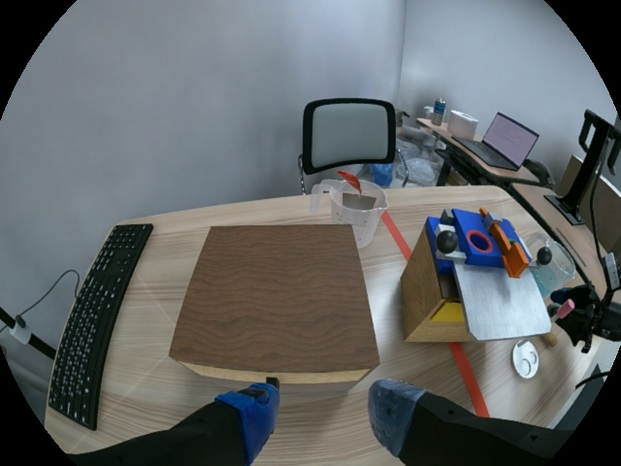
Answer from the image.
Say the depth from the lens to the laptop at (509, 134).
Approximately 736 millimetres.
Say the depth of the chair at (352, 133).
Approximately 895 millimetres.
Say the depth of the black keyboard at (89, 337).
Approximately 207 millimetres.
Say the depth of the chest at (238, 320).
Approximately 155 millimetres.
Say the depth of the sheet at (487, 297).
Approximately 157 millimetres.
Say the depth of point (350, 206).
Approximately 319 millimetres.
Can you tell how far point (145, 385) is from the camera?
I'd say 193 millimetres.
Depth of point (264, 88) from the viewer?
Close to 716 millimetres.
